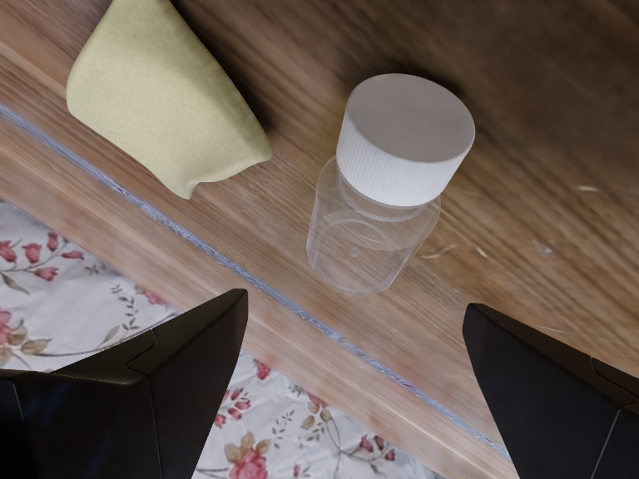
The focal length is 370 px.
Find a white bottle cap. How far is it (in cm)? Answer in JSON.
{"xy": [413, 121], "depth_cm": 10.2}
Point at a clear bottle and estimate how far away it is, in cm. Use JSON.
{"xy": [383, 243], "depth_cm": 12.0}
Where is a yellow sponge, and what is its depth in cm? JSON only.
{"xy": [165, 70], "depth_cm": 15.0}
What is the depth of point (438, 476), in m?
0.682
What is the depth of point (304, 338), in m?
0.380
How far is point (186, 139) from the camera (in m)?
0.179
